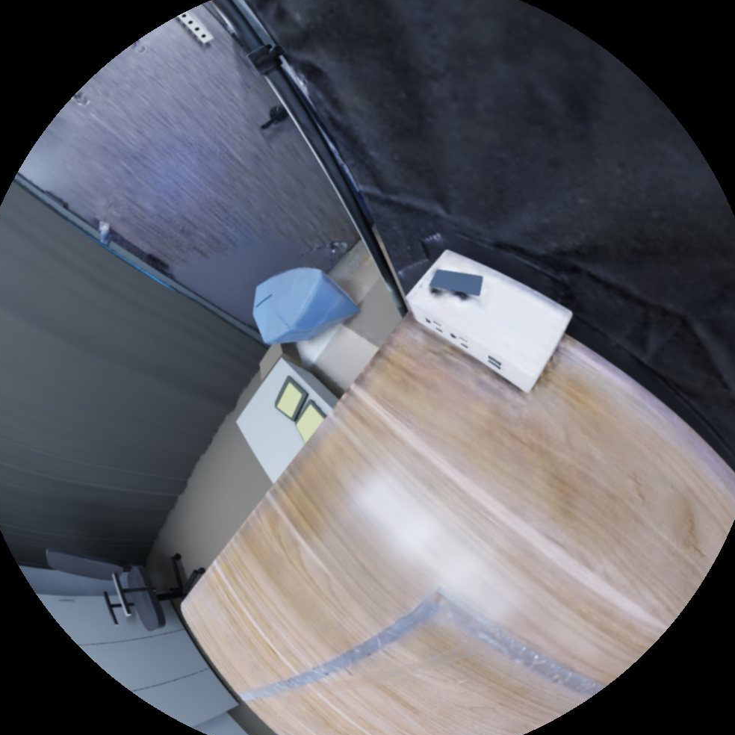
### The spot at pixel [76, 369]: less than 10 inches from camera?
no

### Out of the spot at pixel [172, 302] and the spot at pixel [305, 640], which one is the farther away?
spot at pixel [172, 302]

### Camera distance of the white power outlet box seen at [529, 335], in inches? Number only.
7.5

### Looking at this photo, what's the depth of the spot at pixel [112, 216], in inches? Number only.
25.4

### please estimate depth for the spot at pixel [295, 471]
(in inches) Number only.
11.4

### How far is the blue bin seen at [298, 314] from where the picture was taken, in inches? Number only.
41.9

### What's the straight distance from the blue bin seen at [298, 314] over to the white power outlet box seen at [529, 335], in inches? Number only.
38.6

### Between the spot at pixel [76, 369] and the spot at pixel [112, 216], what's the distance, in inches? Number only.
28.0

